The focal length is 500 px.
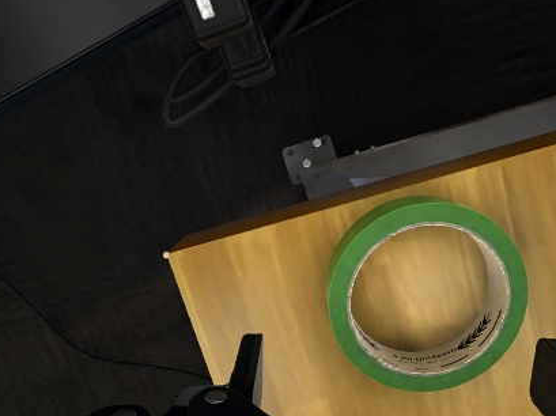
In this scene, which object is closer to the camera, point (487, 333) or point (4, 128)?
point (487, 333)

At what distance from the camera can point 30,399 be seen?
3.558ft

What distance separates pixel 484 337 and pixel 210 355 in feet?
0.48

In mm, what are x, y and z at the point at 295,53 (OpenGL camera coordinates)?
(35, 283, -944)

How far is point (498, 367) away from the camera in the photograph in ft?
0.88

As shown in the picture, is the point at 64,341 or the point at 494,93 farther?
the point at 64,341

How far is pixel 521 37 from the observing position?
3.023ft

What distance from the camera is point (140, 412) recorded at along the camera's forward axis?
0.10 m

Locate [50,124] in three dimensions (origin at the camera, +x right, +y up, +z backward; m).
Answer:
(-0.426, 0.155, -0.984)

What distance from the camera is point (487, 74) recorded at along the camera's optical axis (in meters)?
0.94

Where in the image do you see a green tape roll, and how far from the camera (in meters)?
(491,320), 0.247 meters

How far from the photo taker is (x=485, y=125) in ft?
2.90

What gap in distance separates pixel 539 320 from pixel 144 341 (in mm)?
923

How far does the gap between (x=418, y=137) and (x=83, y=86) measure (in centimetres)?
62.4

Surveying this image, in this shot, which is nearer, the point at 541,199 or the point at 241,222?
the point at 541,199

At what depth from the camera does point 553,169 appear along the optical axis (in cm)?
24.8

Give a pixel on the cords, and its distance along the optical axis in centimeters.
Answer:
(177,123), 31.9 centimeters

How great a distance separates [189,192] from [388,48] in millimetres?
465

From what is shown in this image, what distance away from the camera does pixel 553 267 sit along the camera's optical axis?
0.841ft
